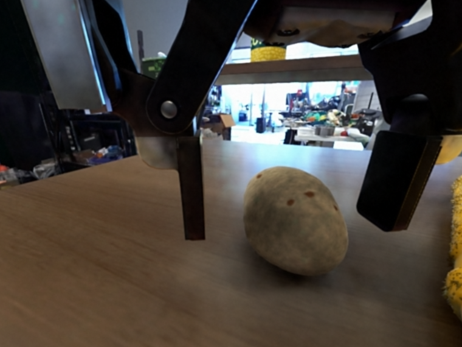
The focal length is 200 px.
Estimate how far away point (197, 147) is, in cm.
6.0
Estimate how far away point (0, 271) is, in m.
0.089
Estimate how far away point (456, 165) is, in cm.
25.5
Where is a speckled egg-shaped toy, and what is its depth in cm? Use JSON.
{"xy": [313, 235], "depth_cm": 6.9}
